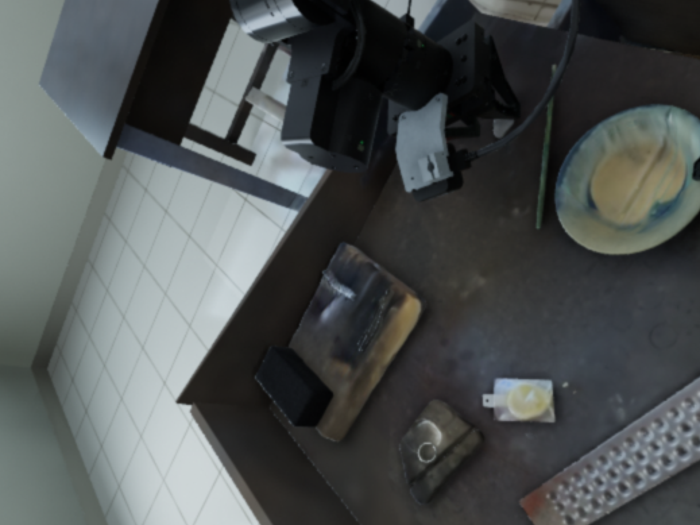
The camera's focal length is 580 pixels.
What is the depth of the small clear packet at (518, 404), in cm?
53.8
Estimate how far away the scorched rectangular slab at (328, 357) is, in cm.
65.1
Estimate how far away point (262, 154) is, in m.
2.329
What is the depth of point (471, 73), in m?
0.471
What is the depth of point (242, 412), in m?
0.748
